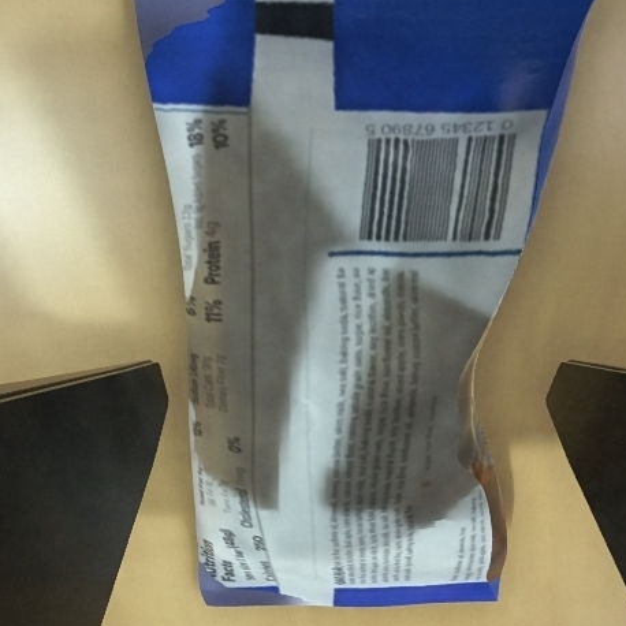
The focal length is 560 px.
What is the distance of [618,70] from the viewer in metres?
0.11

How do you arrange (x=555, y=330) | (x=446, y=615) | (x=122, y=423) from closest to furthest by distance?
(x=122, y=423), (x=555, y=330), (x=446, y=615)

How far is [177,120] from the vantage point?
9.4cm

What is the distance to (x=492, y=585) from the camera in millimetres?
136

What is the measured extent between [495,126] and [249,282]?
49 millimetres

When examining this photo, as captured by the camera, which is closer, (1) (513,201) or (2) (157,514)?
(1) (513,201)

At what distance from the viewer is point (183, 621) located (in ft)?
0.49

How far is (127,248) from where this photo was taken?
11.1 cm

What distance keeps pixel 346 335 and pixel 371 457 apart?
0.074ft

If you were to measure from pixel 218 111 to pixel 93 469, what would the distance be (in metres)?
0.06

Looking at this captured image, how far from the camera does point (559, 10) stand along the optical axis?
8.6cm

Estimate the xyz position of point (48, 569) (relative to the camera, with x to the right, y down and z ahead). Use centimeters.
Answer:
(-3.0, 2.9, 6.6)

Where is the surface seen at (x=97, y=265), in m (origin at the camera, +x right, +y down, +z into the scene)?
(-0.042, -0.009, 0.112)

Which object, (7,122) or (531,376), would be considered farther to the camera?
(531,376)

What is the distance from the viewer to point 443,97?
93 millimetres

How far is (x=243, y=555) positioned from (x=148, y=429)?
4.5 cm

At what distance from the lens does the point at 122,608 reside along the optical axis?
145mm
